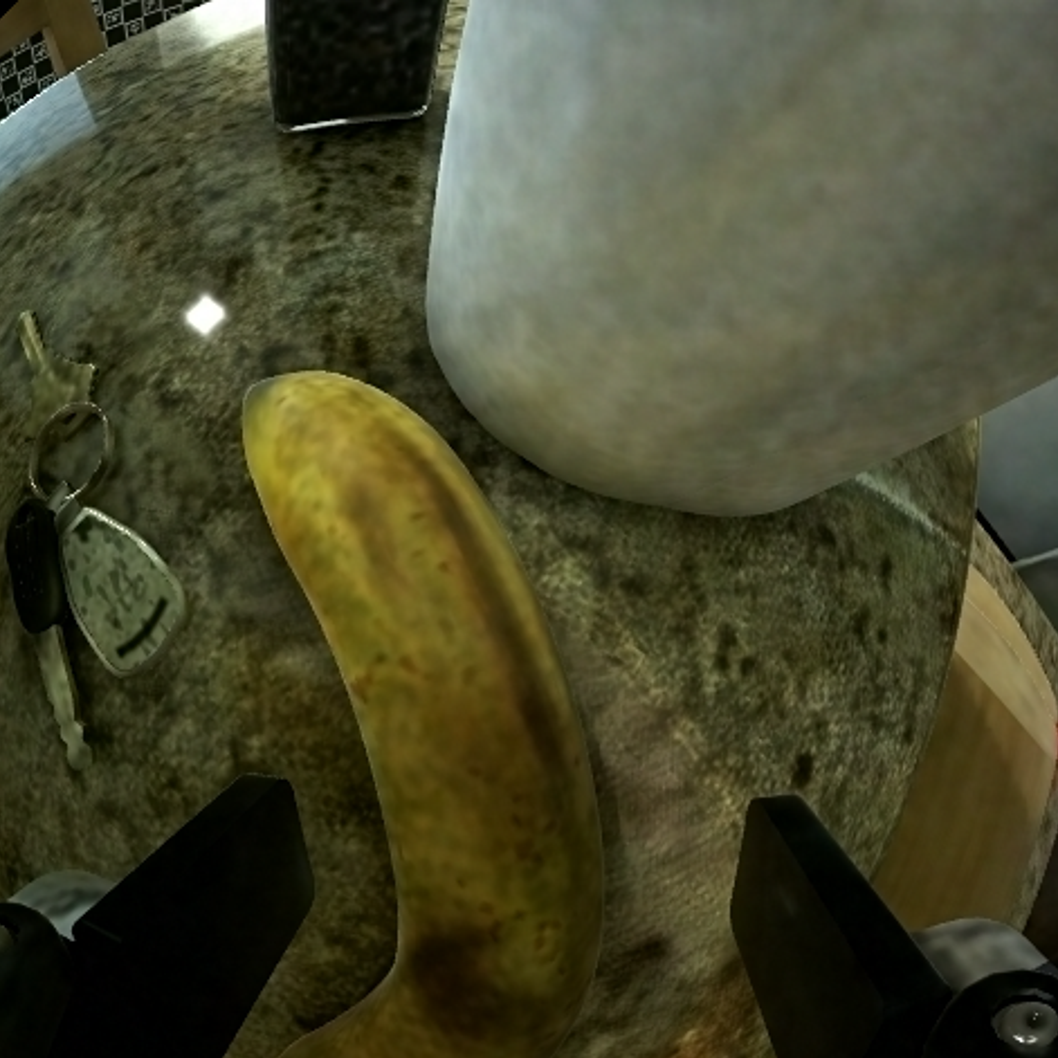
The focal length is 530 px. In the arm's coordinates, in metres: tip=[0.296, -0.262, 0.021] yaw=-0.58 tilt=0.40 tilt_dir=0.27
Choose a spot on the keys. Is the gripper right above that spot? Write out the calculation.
Keys: at (117, 594)
Going straight down, the gripper lands at: (481, 796)
Gap right in the picture: about -0.077 m
Gap up in the picture: about 0.034 m
Picture right, in the arm's axes = (cos(yaw), sin(yaw)) = (cos(-0.58), sin(-0.58)) = (0.836, -0.548)
Picture up, in the arm's axes = (-sin(yaw), cos(yaw)) = (0.548, 0.836)
Move = gap right * picture right + gap up * picture up = -0.077 * (0.836, -0.548) + 0.034 * (0.548, 0.836) = (-0.046, 0.071) m
New position = tip + move = (0.296, -0.262) + (-0.046, 0.071) = (0.250, -0.191) m
Length of the move = sqrt((-0.046)^2 + 0.071^2) = 0.085 m
Lined up (within 0.02 m)? 0.085 >= 0.02, so no
